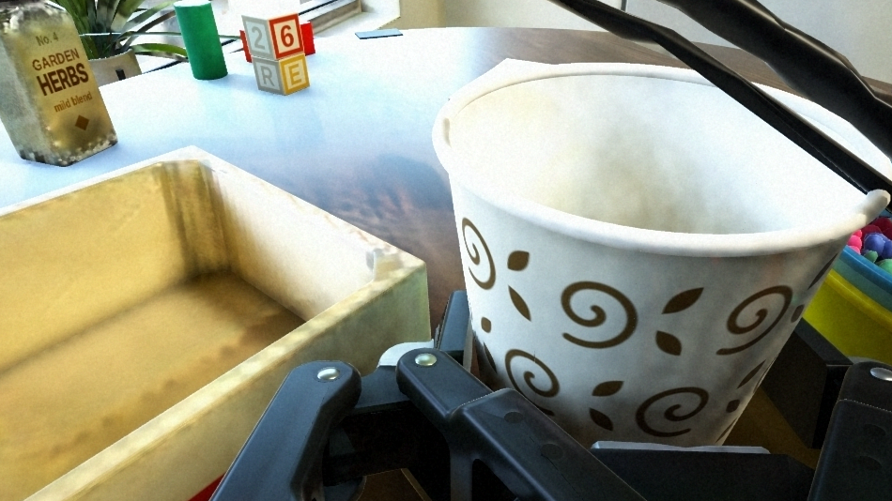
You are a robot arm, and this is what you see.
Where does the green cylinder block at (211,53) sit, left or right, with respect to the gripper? left
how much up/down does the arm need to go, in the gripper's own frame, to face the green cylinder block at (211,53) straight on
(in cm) up 7 centimetres
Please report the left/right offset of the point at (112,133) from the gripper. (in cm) left 29 centimetres
